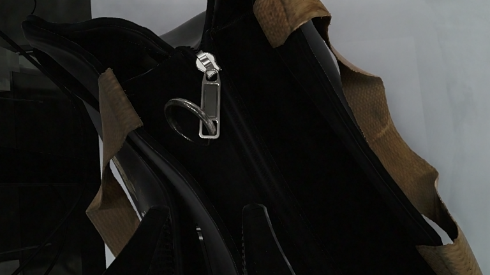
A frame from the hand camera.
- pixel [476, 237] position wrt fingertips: right 184 mm; down 160 mm; forward 168 mm
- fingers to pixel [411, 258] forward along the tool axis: 40 mm
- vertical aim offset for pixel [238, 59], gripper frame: up 21 mm
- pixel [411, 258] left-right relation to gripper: right
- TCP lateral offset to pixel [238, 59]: right 8 mm
